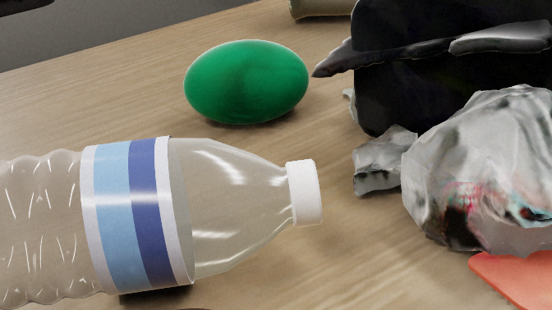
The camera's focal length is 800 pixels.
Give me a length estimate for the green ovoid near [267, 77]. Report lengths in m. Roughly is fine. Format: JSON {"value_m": 0.07}
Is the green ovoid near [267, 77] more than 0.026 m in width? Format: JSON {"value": true}
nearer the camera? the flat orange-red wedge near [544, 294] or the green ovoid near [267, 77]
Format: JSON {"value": "flat orange-red wedge"}
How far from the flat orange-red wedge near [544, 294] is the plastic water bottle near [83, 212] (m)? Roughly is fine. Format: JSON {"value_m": 0.18}
